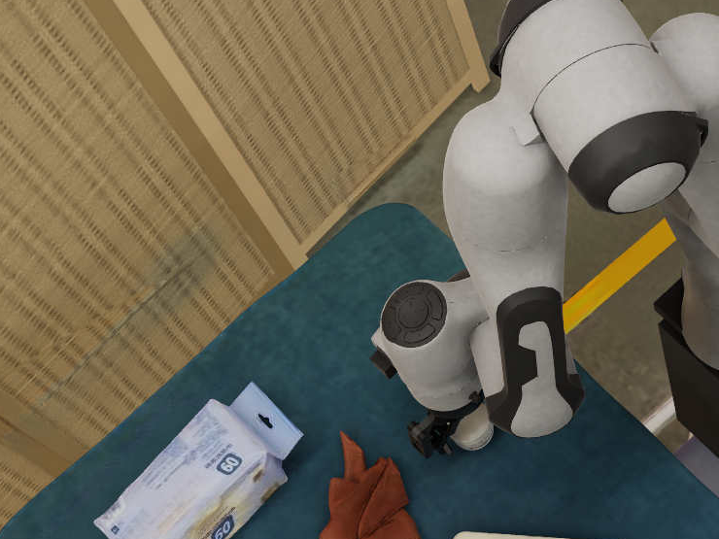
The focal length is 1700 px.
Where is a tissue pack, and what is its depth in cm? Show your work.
Location: (162, 517)
Edge pixels: (165, 447), (242, 525)
Apparent size = √((242 - 165)² + (525 - 447)²) = 110 px
Actual size ≈ 13.3 cm
Distance from the camera = focal length × actual size / apparent size = 1700 × 13.3 / 110 = 205.5 cm
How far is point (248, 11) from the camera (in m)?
2.434
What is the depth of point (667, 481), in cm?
194.0
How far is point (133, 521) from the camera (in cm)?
197.3
